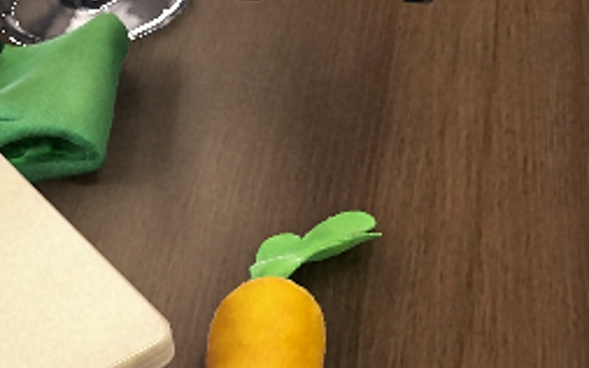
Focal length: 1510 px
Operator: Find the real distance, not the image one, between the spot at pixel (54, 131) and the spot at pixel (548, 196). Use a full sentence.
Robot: Going straight from the spot at pixel (54, 131) to the spot at pixel (548, 196) covers 0.197m.
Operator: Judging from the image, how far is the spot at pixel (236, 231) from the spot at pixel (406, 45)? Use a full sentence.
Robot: The distance from the spot at pixel (236, 231) to the spot at pixel (406, 45) is 0.140m.
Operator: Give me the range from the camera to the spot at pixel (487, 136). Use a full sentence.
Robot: The spot at pixel (487, 136) has a depth from the camera of 0.624m.
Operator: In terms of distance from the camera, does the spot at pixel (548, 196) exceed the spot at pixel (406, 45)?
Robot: no
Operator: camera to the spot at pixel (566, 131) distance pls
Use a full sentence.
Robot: The distance from the camera to the spot at pixel (566, 131) is 0.621m.
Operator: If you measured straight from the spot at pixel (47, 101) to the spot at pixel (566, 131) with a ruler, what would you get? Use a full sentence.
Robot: The spot at pixel (566, 131) lies at a distance from the spot at pixel (47, 101) of about 0.212m.
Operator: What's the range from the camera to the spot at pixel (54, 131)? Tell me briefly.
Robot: The depth of the spot at pixel (54, 131) is 0.606m.
